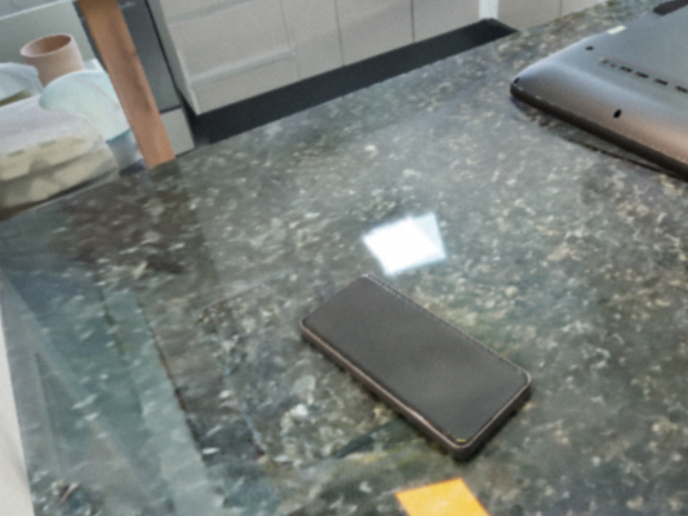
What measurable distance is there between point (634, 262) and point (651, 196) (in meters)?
0.094

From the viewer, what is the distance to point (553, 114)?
2.210 ft

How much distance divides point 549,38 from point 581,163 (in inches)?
11.68

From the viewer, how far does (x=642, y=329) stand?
446mm

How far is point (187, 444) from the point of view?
42.4 centimetres

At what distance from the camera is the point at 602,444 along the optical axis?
0.384m

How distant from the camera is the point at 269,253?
1.855ft

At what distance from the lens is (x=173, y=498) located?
394 millimetres

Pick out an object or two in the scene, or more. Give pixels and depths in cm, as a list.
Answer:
- black smartphone (460, 387): 41.4 cm

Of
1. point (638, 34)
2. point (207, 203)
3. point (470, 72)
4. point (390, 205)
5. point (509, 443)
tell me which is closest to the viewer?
point (509, 443)

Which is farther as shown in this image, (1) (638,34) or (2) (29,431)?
(1) (638,34)

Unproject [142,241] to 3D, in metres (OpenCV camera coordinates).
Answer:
(-0.197, -0.016, 0.603)

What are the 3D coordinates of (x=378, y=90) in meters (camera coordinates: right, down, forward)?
(0.044, -0.210, 0.773)

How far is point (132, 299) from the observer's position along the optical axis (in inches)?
21.34

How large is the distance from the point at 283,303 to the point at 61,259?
241 millimetres

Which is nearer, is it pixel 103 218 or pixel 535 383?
pixel 535 383

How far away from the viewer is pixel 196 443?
423 millimetres

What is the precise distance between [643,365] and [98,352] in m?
0.417
